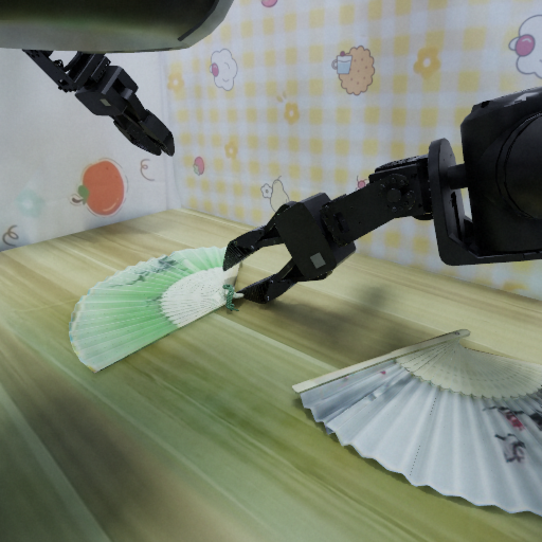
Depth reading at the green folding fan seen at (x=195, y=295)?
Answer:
21.0 inches, roughly.
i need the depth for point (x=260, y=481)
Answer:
11.6 inches, roughly.
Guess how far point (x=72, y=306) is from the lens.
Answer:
That's 20.4 inches.
